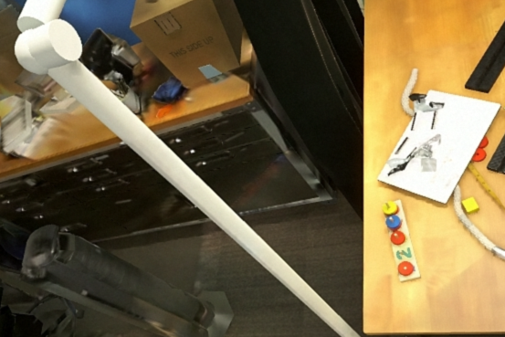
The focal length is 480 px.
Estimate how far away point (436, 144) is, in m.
1.250
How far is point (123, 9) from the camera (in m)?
2.276
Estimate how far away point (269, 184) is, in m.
2.173
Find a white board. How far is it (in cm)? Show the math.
Position in the image: (421, 151)
Opposite edges: (405, 129), (473, 155)
Apparent span = sqrt((473 - 405)**2 + (155 - 129)**2) = 73 px
Real span ~ 19.6 cm
Distance from the camera = focal length * real span / apparent span = 480 * 19.6 / 73 = 128.9 cm
